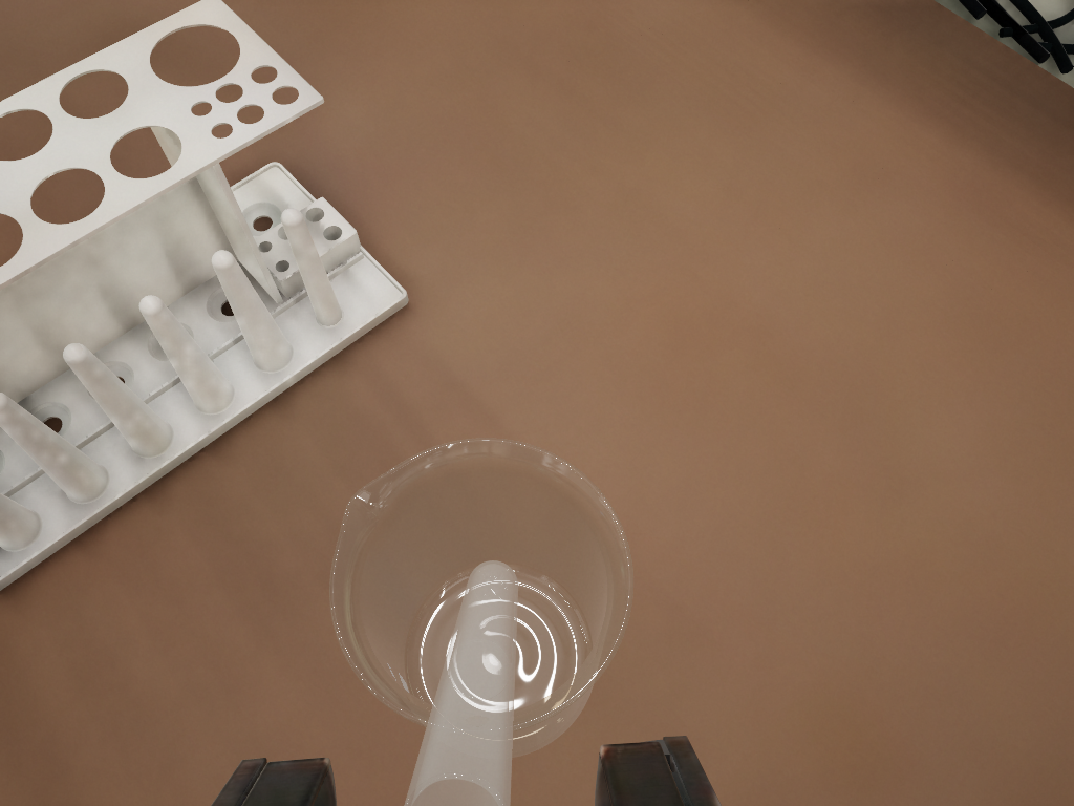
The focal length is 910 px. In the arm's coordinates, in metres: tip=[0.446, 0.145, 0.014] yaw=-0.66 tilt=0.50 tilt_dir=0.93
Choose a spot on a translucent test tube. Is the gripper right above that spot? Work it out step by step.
Translucent test tube: at (472, 682)
Going straight down, the gripper lands at: (476, 799)
Gap right in the picture ≈ -0.001 m
Gap up in the picture ≈ 0.024 m
Picture right, in the arm's axes = (cos(yaw), sin(yaw)) = (cos(-0.66), sin(-0.66)) = (0.790, -0.613)
Picture up, in the arm's axes = (-sin(yaw), cos(yaw)) = (0.613, 0.790)
Move = gap right × picture right + gap up × picture up = -0.001 × (0.790, -0.613) + 0.024 × (0.613, 0.790) = (0.014, 0.020) m
Target = tip + move = (0.446, 0.145) + (0.014, 0.020) = (0.460, 0.165) m
Length of the move = √(0.014² + 0.020²) = 0.024 m
Lined up (within 0.02 m)? 0.024 ≥ 0.02, so no
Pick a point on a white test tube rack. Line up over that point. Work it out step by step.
White test tube rack: at (130, 267)
Going straight down, the gripper lands at: (476, 799)
Gap right in the picture ≈ -0.136 m
Gap up in the picture ≈ 0.207 m
Picture right, in the arm's axes = (cos(yaw), sin(yaw)) = (cos(-0.66), sin(-0.66)) = (0.790, -0.613)
Picture up, in the arm's axes = (-sin(yaw), cos(yaw)) = (0.613, 0.790)
Move = gap right × picture right + gap up × picture up = -0.136 × (0.790, -0.613) + 0.207 × (0.613, 0.790) = (0.019, 0.247) m
Target = tip + move = (0.446, 0.145) + (0.019, 0.247) = (0.465, 0.392) m
Length of the move = √(0.019² + 0.247²) = 0.248 m
Lined up before moving (within 0.02 m)? 0.248 ≥ 0.02, so no
